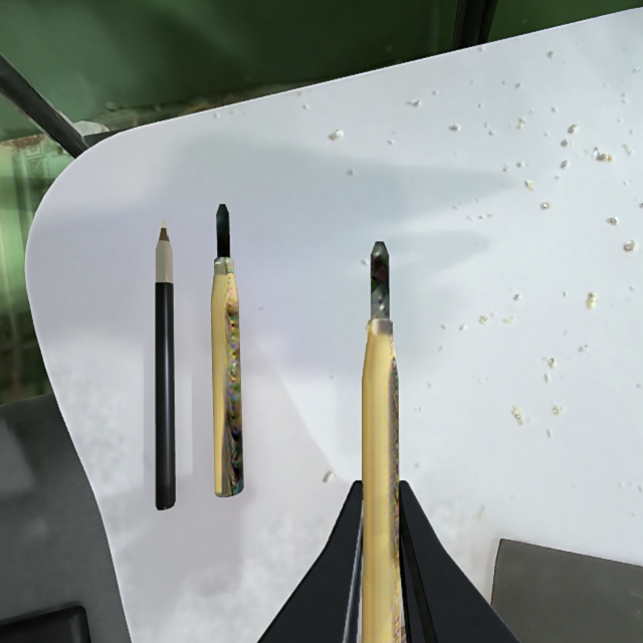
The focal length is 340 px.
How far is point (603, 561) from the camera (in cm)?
16.0
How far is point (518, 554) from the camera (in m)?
0.160
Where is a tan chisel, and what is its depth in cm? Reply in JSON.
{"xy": [377, 510], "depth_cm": 10.7}
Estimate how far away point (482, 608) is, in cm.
6.5
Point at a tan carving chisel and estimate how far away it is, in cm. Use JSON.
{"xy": [230, 362], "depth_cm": 15.8}
